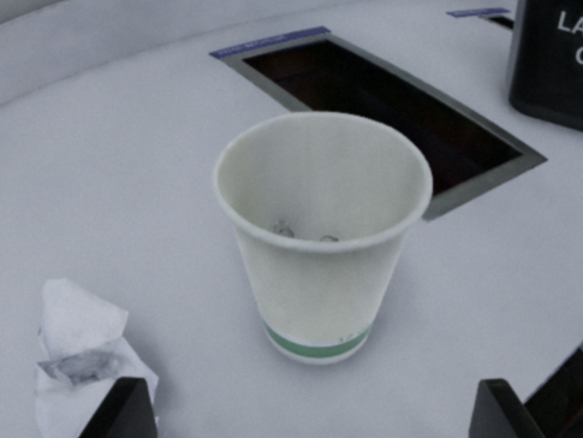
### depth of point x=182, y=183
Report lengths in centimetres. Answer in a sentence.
Point x=182, y=183 sits about 34.8 cm away.

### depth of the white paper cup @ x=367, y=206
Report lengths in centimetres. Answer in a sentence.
The white paper cup @ x=367, y=206 sits about 22.8 cm away.

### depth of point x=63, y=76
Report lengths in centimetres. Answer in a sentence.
Point x=63, y=76 sits about 53.2 cm away.

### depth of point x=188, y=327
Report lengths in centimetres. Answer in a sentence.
Point x=188, y=327 sits about 24.9 cm away.

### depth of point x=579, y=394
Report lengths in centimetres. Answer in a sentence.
Point x=579, y=394 sits about 102.1 cm away.

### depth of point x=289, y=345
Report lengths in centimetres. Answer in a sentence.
Point x=289, y=345 sits about 22.0 cm away.

